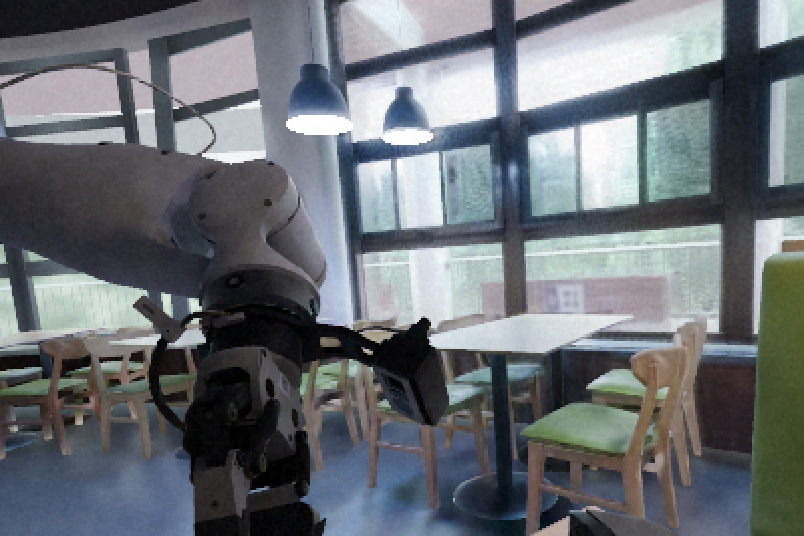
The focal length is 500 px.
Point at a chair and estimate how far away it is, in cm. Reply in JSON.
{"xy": [613, 438], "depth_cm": 169.1}
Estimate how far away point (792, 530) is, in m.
0.925
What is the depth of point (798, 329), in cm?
90.1
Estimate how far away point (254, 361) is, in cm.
28.5
